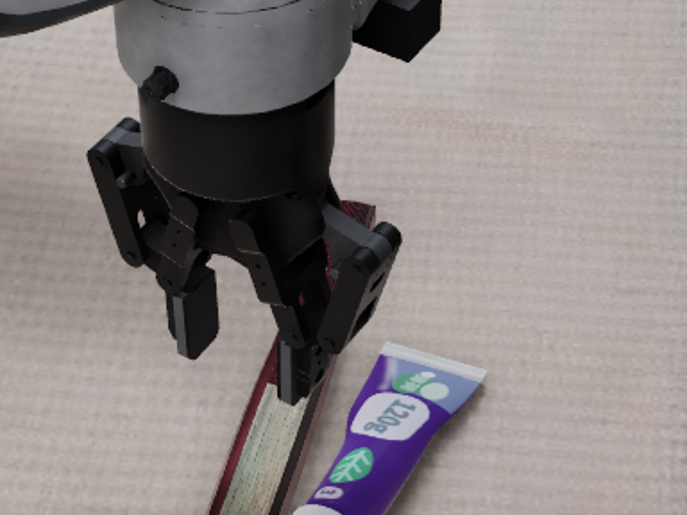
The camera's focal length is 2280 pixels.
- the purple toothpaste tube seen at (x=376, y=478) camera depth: 0.989 meters
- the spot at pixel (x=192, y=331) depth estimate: 0.963 meters
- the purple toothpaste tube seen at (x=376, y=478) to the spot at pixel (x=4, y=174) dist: 0.306 meters
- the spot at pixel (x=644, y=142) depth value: 1.205 meters
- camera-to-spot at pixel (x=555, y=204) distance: 1.167 meters
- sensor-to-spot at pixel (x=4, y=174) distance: 1.184 meters
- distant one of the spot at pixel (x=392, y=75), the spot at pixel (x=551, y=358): the spot at pixel (x=392, y=75)
